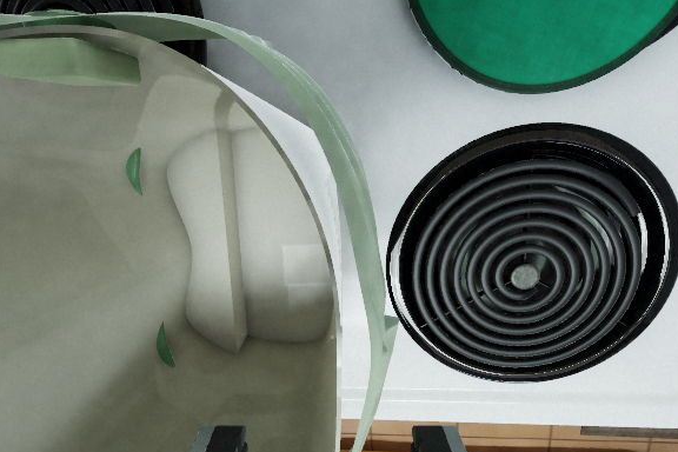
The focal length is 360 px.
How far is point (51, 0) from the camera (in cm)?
29.3
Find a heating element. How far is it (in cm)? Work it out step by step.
Pixel: (520, 278)
Endpoints: (416, 244), (638, 280)
Size in the image = √((638 − 416)² + (280 − 244)²) = 225 px
Physical size ≈ 18.8 cm
Distance = focal length × physical size ÷ size in the image = 360 × 18.8 ÷ 225 = 30.1 cm
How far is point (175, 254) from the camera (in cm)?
30.0
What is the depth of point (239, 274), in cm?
34.5
